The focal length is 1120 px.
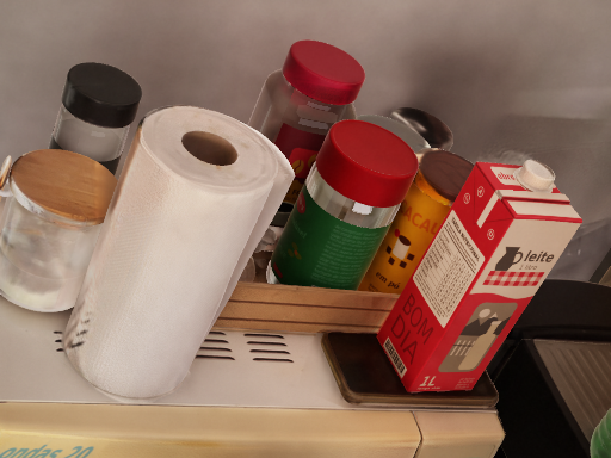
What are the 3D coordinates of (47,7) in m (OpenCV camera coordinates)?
(-0.231, -0.198, 1.000)

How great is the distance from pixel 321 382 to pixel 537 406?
0.26m

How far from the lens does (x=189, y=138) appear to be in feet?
2.62

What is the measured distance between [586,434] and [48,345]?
1.648 feet

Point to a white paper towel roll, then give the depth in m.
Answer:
(202, 245), 0.772 m

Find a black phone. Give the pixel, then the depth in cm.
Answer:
(376, 377), 95.9 cm

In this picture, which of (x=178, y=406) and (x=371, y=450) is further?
(x=371, y=450)

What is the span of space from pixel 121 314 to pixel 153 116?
145mm

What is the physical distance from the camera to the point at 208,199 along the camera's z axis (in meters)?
0.75

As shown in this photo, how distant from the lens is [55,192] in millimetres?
847

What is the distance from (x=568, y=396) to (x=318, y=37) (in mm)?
427

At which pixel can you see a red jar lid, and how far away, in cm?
[374, 162], 92.0 cm

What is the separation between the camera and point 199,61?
1.08 m

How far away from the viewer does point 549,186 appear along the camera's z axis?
0.90 meters

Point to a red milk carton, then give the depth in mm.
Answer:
[443, 330], 923 mm

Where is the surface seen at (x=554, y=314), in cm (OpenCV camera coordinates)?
(25.9, 8.9, 116.4)

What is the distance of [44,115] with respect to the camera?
107.4cm

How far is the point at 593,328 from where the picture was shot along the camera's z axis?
1170 mm

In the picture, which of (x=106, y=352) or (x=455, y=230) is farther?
(x=455, y=230)

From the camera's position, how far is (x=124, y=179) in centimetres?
78.1

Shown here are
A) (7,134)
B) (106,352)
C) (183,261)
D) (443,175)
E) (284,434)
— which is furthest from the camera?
(7,134)
